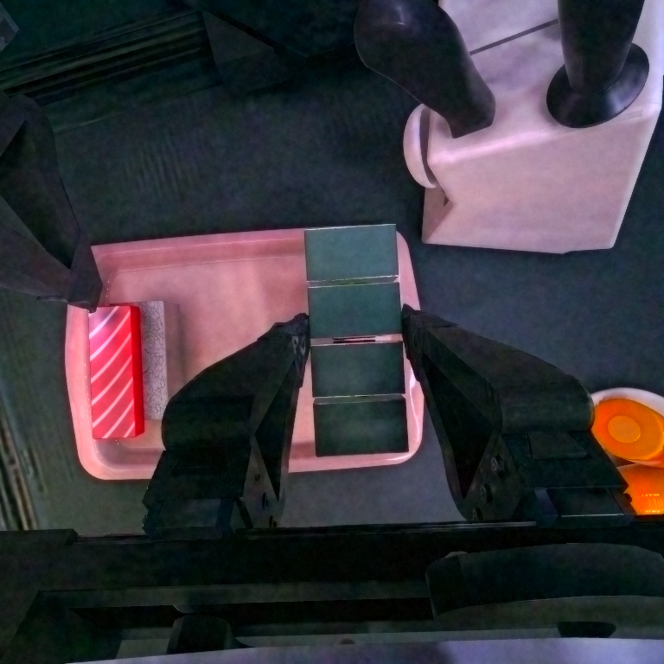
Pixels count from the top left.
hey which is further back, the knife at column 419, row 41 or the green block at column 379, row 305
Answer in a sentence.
When the knife at column 419, row 41 and the green block at column 379, row 305 are compared by camera distance, the farther is the green block.
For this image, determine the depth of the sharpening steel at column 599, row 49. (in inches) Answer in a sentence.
The depth of the sharpening steel at column 599, row 49 is 3.2 inches.
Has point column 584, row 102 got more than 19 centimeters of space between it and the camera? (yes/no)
No
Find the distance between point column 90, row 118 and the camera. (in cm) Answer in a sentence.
From the lens, point column 90, row 118 is about 24.1 centimeters away.
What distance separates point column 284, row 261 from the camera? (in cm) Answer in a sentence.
Measured from the camera, point column 284, row 261 is 23.1 centimeters away.
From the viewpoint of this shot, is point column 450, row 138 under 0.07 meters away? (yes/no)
No
